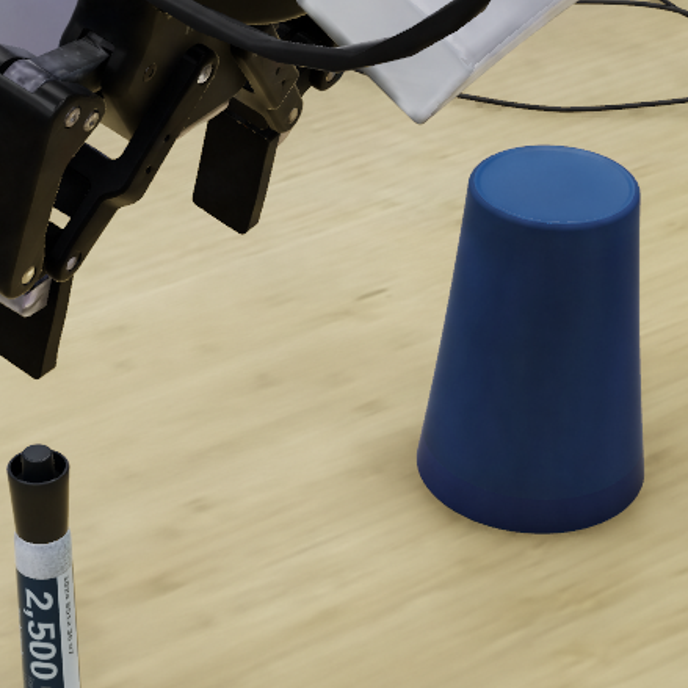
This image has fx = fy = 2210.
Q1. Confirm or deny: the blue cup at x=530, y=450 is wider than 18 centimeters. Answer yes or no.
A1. No

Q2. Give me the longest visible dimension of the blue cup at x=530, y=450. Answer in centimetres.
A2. 13.9 centimeters

